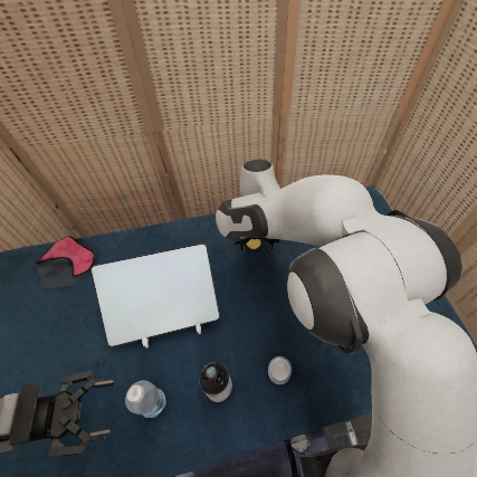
Length of the straight line joining the whiteboard located at [122, 288] and the bottle located at [216, 387]?
=> 35.6cm
Judging by the image, how wide do you think the whiteboard is?
=> 30.1cm
Which is the more faraway one, the bottle located at [216, 387] or the whiteboard?
=> the whiteboard
